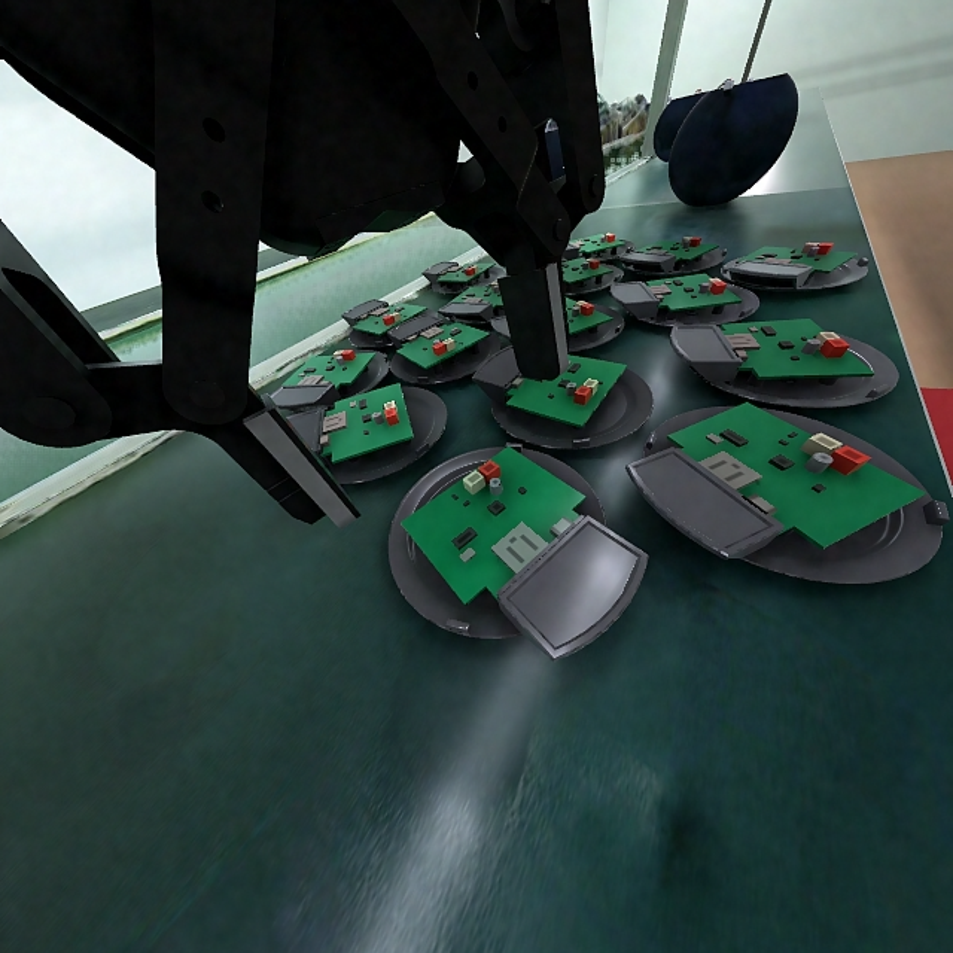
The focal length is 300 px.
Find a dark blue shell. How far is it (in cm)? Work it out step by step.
Position in the image: (746, 145)
Opposite edges: (698, 101), (768, 171)
Span in pixels = √((768 - 698)² + (171 - 101)²) = 99 px
Physical span ≈ 12.6 cm
Distance from the camera = focal length · physical span / span in pixels = 300 · 12.6 / 99 = 38.2 cm
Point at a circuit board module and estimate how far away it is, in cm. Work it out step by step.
Position in the image: (511, 518)
Opposite edges: (440, 626), (586, 481)
Span in pixels = √((586 - 440)² + (626 - 481)²) = 206 px
Physical span ≈ 8.2 cm
Distance from the camera = focal length · physical span / span in pixels = 300 · 8.2 / 206 = 11.9 cm
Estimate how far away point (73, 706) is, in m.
0.108
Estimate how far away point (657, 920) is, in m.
0.062
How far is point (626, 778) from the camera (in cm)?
7.6
